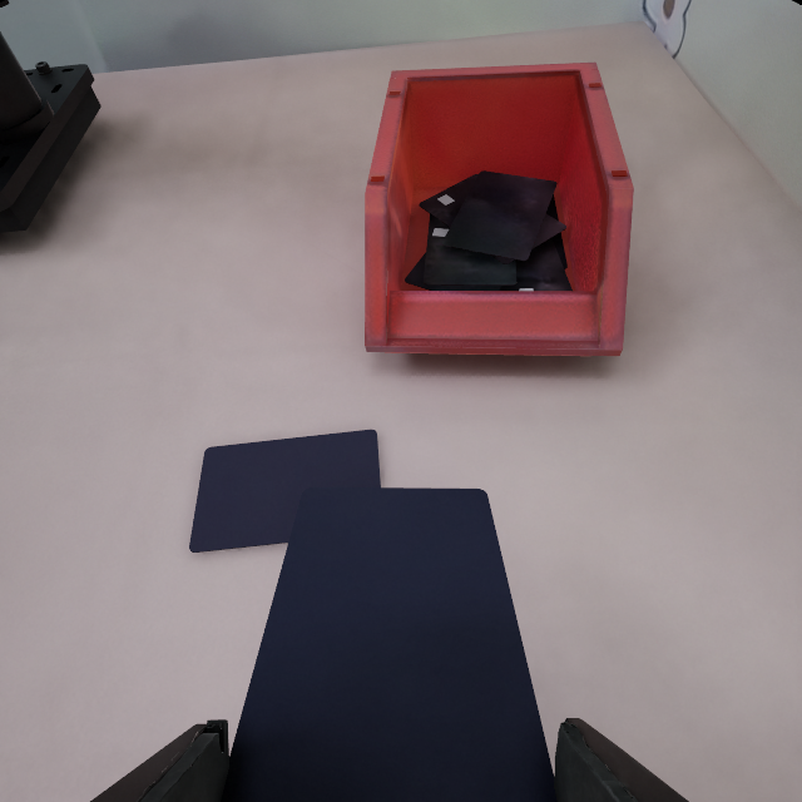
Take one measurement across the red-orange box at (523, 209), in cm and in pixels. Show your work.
Physical size ≈ 12.4 cm
Edges: (364, 209), (632, 209)
Size in pixels = 632 - 364 = 268 px
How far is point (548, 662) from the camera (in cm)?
19.7
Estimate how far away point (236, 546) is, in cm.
23.1
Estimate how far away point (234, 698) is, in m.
0.198
